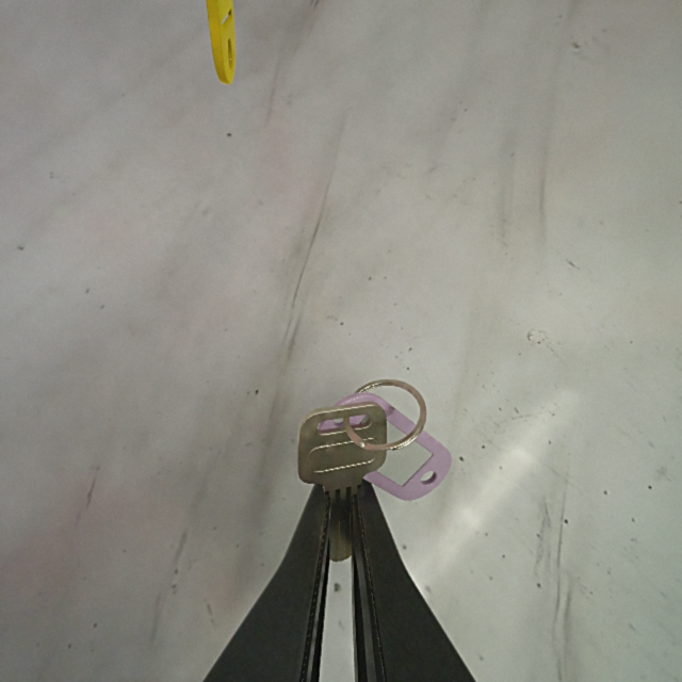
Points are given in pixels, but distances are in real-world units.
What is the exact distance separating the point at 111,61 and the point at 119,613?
1.079 ft

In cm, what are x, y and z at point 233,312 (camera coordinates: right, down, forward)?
(-5.9, -1.6, 17.1)

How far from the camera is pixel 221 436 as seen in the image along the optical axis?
6.17 inches

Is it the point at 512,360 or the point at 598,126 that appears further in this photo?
the point at 598,126

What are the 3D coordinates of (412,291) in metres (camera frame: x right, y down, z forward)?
(0.040, -0.027, 0.172)

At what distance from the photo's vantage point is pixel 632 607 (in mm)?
138

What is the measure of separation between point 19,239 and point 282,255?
0.158 meters

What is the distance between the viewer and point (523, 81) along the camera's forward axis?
201mm

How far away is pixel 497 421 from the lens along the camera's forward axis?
15.6cm

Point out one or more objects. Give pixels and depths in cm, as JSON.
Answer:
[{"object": "yellow key tag", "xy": [226, 23], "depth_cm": 7.2}, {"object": "lilac key tag", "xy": [362, 431], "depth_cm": 7.9}]

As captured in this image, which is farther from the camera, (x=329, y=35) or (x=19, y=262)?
(x=329, y=35)

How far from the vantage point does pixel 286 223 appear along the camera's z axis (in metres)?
0.182

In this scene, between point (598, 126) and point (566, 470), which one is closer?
point (566, 470)

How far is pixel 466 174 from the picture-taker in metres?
0.187

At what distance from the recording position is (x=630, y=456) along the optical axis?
151 millimetres

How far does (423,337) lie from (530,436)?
71 millimetres

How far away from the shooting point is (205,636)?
5.44 inches

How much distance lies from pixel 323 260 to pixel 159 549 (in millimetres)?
166
